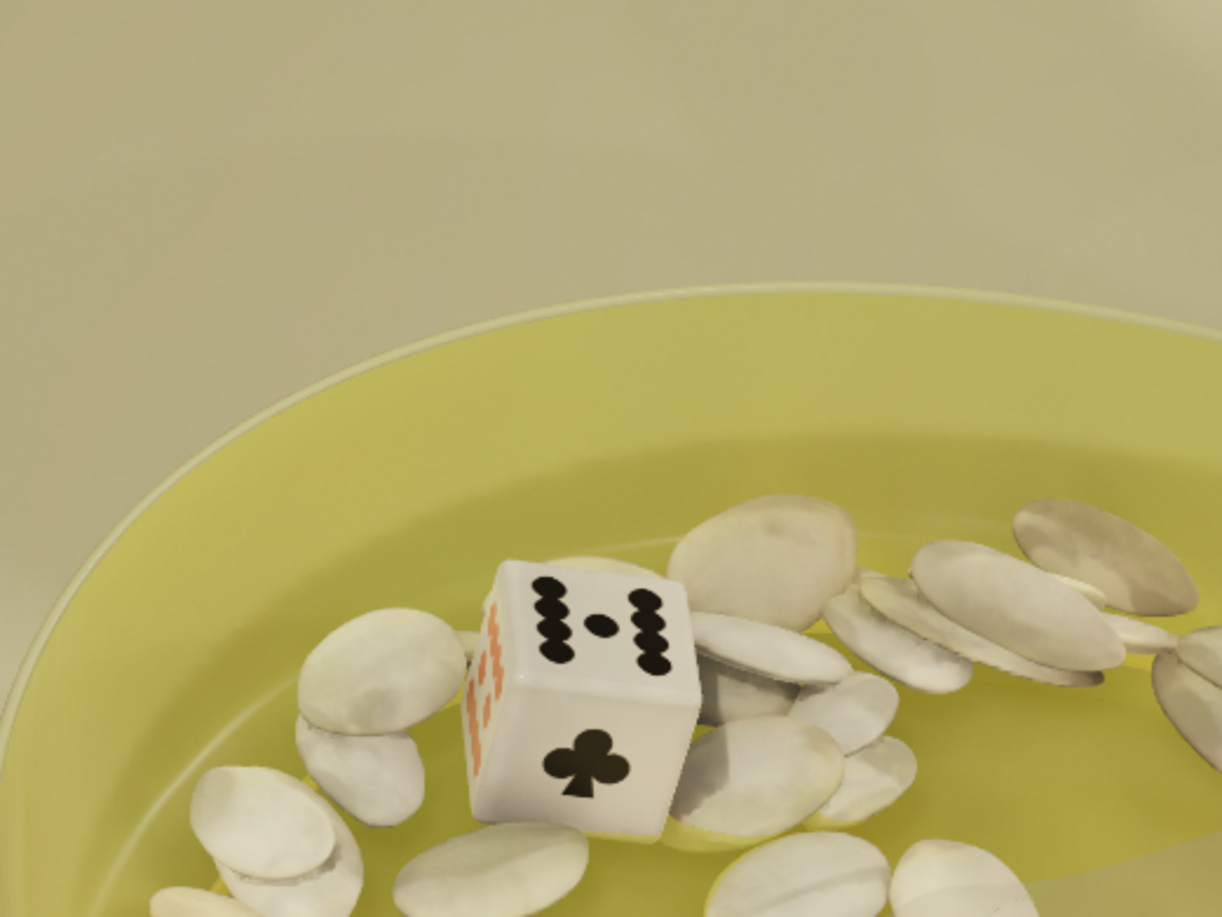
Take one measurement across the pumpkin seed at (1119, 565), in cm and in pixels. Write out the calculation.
Physical size ≈ 1.7 cm
Edges: (1019, 509), (1193, 607)
Size in pixels = √((1193 - 1019)² + (607 - 509)²) = 200 px
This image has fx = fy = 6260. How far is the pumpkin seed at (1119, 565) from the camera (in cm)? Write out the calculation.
Distance from the camera = focal length · physical size / size in pixels = 6260 · 1.7 / 200 = 53.2 cm
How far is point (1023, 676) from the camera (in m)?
0.53
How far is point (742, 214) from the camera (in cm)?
58.6
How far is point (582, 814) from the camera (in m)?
0.50
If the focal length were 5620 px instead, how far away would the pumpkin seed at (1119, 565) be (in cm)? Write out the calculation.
Distance from the camera = focal length · physical size / size in pixels = 5620 · 1.7 / 200 = 47.8 cm
